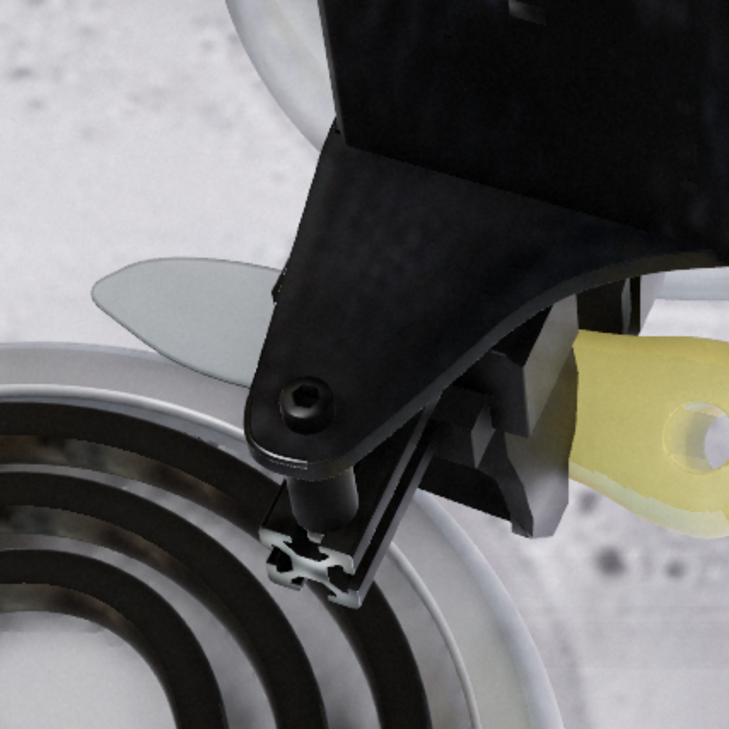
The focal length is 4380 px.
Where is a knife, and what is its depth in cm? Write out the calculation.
Pixel: (675, 398)
Opposite edges: (676, 532), (688, 336)
Apparent span = sqrt((688 - 676)^2 + (532 - 336)^2) = 196 px
True span ≈ 2.2 cm
Distance from the camera = focal length * true span / apparent span = 4380 * 2.2 / 196 = 49.2 cm
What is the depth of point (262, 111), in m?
0.576
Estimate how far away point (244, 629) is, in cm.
51.5
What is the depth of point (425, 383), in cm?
42.5
